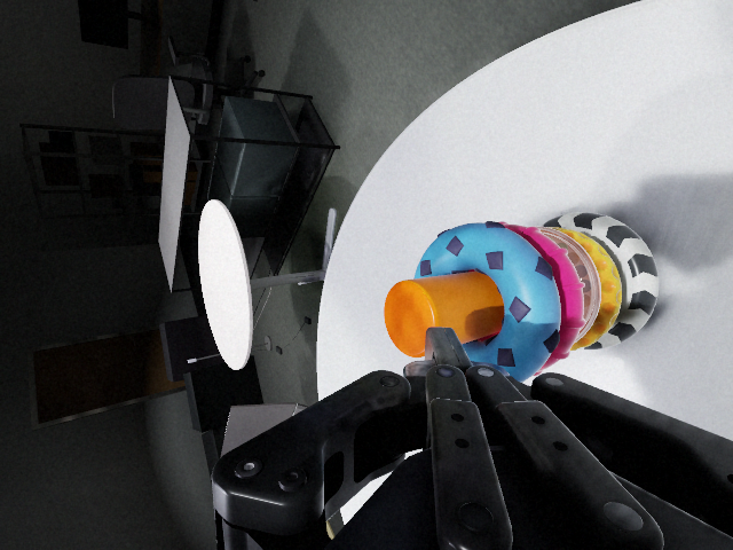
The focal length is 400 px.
[request] What depth would a depth sensor at the camera report for the point at (670, 30)?
[reply] 25.4cm
[request] Please tell me the depth of the point at (621, 377) as seen from the camera.
[reply] 30.5cm
[request] Would the point at (649, 245) be more than 20cm from the camera in this shot? Yes or no?
[reply] Yes
[request] How far is the point at (341, 235) from where the picture was taken?
[reply] 60.9cm
[request] The point at (655, 403) is how far from the point at (649, 245)?
[reply] 11.5cm
